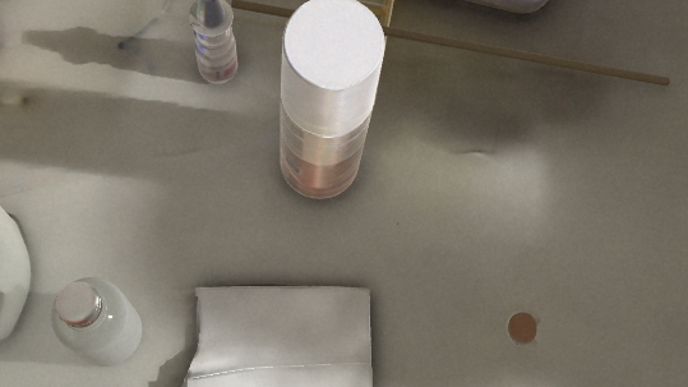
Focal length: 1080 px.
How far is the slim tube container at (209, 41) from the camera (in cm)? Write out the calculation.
Physical span ≈ 2.3 cm
Endpoints: (194, 43), (234, 39)
Span in the image = sqrt((234 - 194)^2 + (43 - 39)^2) = 40 px
Depth = focal length * physical span / span in the image = 1080 * 2.3 / 40 = 62.1 cm
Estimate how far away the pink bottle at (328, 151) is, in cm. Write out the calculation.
Physical span ≈ 4.4 cm
Endpoints: (280, 147), (360, 155)
Span in the image = sqrt((360 - 280)^2 + (155 - 147)^2) = 80 px
Depth = focal length * physical span / span in the image = 1080 * 4.4 / 80 = 59.4 cm
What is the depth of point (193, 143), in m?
0.647
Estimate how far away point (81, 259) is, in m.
0.618
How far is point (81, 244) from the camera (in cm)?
62.1
